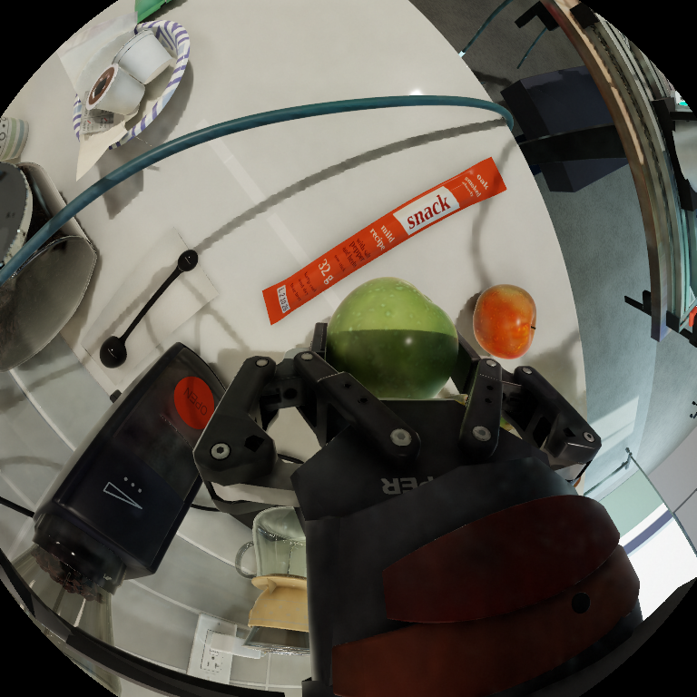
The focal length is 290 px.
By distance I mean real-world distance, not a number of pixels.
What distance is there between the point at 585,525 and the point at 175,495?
0.829ft

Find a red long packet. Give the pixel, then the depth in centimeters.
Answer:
[474, 186], 20.6 centimeters

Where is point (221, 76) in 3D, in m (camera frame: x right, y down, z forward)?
(-0.115, -0.248, 0.160)

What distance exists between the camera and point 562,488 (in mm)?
44

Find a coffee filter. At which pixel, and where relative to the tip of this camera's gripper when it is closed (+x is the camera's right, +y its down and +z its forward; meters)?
(296,647), offset (-0.082, 0.347, 0.022)

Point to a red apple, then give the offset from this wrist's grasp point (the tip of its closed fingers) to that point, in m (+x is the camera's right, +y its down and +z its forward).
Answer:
(495, 328), offset (0.101, -0.009, 0.047)

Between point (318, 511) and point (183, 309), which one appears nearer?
point (318, 511)

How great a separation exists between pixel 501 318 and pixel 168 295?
0.32 metres

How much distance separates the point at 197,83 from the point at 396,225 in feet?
0.79

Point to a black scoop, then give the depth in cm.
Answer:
(115, 356), 26.8 cm

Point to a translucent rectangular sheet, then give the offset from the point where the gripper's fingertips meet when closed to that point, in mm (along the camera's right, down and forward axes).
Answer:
(158, 325), offset (-233, -18, 96)

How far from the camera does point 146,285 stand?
0.25m

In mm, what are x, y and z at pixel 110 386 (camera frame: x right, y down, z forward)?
(-341, 54, 311)

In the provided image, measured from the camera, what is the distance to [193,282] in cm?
25.0

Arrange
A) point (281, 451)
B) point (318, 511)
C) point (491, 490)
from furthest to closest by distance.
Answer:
point (281, 451) → point (318, 511) → point (491, 490)

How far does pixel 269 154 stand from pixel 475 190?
0.592 feet

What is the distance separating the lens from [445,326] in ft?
0.41

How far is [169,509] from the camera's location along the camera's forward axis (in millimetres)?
173

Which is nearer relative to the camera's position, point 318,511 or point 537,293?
point 318,511

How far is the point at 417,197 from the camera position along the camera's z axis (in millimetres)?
214

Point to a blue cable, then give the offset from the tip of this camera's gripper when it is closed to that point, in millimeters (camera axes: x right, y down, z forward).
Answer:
(239,125), offset (-79, -108, -64)

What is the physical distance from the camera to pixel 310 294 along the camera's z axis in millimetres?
254

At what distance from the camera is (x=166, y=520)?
0.17m
